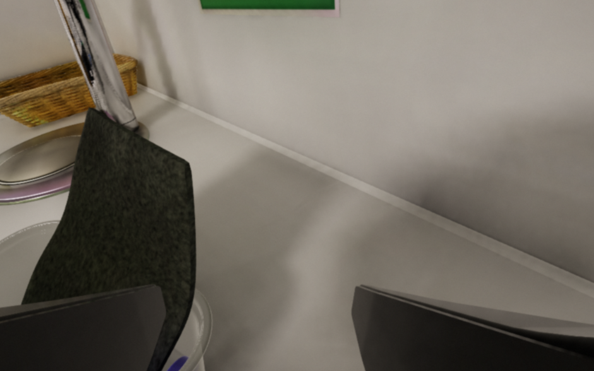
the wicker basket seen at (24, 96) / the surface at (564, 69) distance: 64 centimeters
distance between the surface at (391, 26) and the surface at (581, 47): 10 centimeters
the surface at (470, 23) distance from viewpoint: 19 centimeters
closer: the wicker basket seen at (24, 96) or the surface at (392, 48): the surface at (392, 48)
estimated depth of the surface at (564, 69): 17 centimeters
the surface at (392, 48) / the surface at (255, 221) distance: 16 centimeters
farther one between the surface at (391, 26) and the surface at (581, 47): the surface at (391, 26)
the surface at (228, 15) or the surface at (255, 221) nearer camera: the surface at (255, 221)
